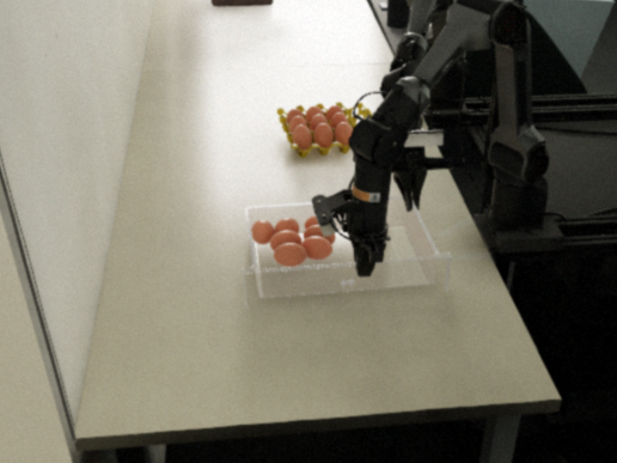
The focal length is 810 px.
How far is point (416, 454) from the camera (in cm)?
213.3
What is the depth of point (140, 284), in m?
1.409
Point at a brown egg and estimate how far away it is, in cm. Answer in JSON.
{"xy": [292, 254], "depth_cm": 141.3}
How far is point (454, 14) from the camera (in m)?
1.200
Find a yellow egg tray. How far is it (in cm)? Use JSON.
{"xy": [347, 147], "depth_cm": 178.0}
